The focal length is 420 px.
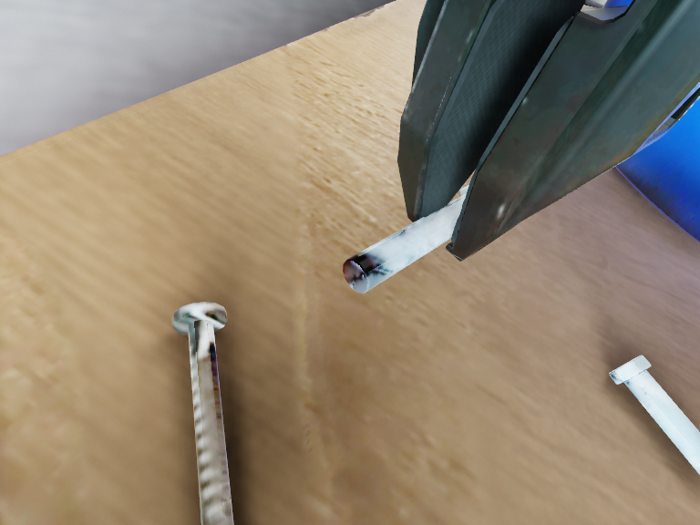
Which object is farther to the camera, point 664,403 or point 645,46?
point 664,403

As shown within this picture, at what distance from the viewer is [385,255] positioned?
8.4 cm

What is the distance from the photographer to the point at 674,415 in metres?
0.124

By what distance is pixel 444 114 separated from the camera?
69 mm

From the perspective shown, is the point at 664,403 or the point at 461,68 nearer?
the point at 461,68

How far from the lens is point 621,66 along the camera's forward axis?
0.053 metres

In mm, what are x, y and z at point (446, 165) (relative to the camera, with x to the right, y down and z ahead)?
(19, -19, 83)

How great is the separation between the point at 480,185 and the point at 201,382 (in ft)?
0.238

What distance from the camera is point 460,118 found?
72mm

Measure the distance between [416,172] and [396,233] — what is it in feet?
0.045

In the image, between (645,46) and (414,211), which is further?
(414,211)

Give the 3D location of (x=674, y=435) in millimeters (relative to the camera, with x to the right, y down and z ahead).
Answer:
(95, 50, 124)

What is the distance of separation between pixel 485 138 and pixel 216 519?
0.092 metres

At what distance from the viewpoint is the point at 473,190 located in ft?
0.241

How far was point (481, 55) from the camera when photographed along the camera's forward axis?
0.205 feet

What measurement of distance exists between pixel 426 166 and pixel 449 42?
0.073 ft

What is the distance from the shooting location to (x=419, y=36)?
0.242ft

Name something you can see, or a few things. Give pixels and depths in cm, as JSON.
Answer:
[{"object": "long screw", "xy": [190, 320], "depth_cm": 10.3}]
